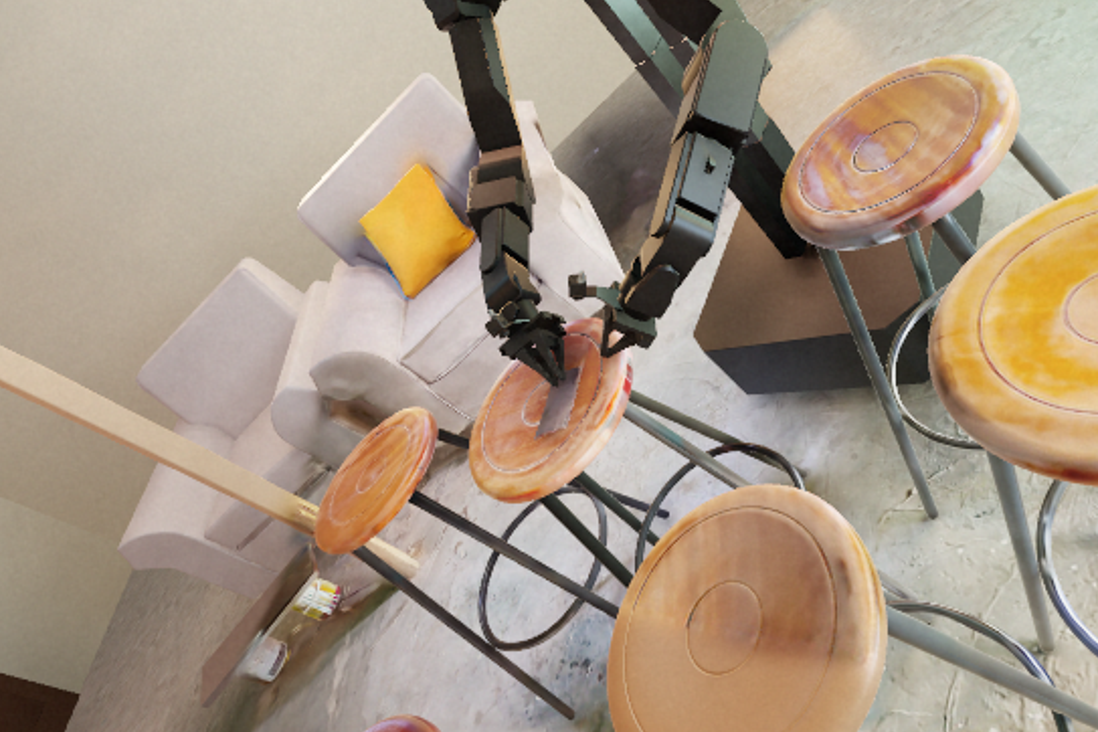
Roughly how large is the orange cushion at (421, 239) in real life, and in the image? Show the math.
True size: about 35.8 cm
Opposite edges: (382, 198), (446, 266)
Apparent size = sqrt((446 - 382)^2 + (266 - 198)^2) = 93 px
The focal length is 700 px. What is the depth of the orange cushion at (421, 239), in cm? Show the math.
Depth = focal length * true size / apparent size = 700 * 35.8 / 93 = 269.5 cm
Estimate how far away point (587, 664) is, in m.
1.780
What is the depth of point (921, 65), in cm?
94.4
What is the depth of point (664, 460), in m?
2.026
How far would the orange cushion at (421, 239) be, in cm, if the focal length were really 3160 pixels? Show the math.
Depth = focal length * true size / apparent size = 3160 * 35.8 / 93 = 1216.4 cm
